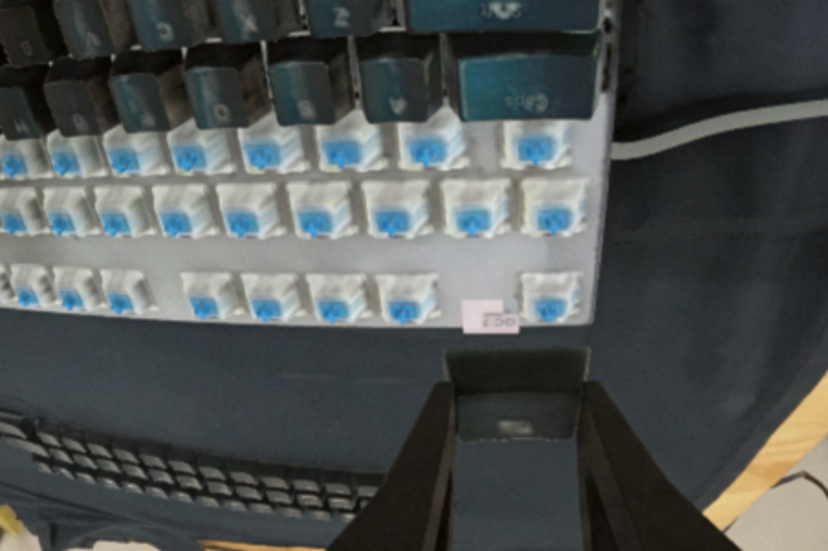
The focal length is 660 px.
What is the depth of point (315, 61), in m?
0.124
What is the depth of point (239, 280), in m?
0.173
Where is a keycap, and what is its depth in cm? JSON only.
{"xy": [389, 63], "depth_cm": 12.4}
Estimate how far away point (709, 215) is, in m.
0.194
